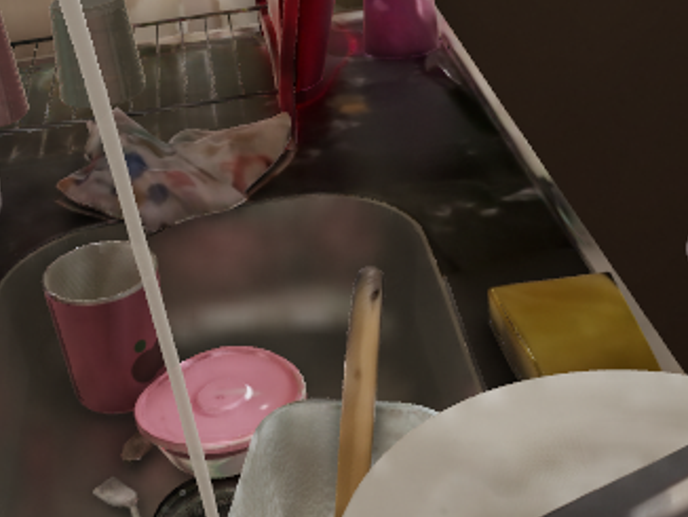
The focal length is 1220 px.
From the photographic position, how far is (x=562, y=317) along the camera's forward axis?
0.716 meters

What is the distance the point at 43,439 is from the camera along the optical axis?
2.822 feet

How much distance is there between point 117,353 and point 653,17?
0.884 m

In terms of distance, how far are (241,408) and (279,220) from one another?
0.559ft

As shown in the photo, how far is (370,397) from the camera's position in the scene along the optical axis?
69.6 cm

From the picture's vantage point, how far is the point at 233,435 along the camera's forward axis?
81.3 cm

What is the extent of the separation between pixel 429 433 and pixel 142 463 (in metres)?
0.288

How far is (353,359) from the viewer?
2.298ft

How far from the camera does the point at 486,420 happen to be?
62.9 cm

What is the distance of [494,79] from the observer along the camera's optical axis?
4.569 feet

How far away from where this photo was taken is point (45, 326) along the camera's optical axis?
0.922 m

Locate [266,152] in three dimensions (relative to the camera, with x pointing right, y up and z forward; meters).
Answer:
(-0.060, 0.082, 0.951)

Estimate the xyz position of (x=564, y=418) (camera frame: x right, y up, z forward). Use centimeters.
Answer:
(10.8, -7.8, 62.7)

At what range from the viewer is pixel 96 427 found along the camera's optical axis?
2.883 feet

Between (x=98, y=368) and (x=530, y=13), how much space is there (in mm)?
735

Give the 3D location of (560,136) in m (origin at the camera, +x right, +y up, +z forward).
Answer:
(0.257, 0.147, 1.476)
